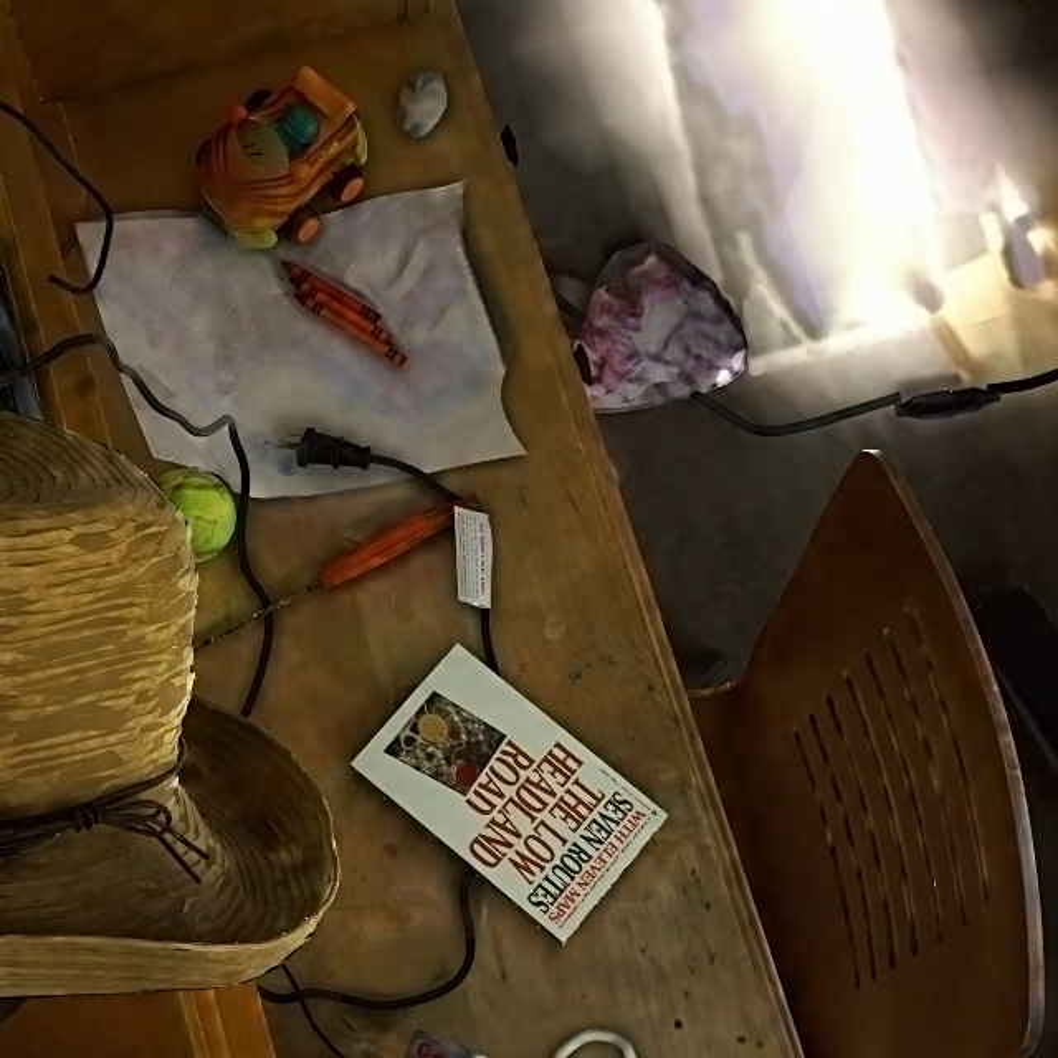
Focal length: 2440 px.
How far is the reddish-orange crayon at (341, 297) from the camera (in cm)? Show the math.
True size ~ 8.1 cm
Edges: (281, 262), (380, 320)
Size in the image = sqrt((380 - 281)**2 + (320 - 262)**2) = 115 px
Depth = focal length * true size / size in the image = 2440 * 8.1 / 115 = 171.9 cm
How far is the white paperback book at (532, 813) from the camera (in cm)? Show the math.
True size ~ 17.5 cm
Edges: (401, 706), (615, 881)
Size in the image = sqrt((615 - 401)**2 + (881 - 706)**2) = 276 px
Depth = focal length * true size / size in the image = 2440 * 17.5 / 276 = 154.7 cm
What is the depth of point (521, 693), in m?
1.590
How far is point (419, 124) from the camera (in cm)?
170.5
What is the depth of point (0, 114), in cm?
129.7
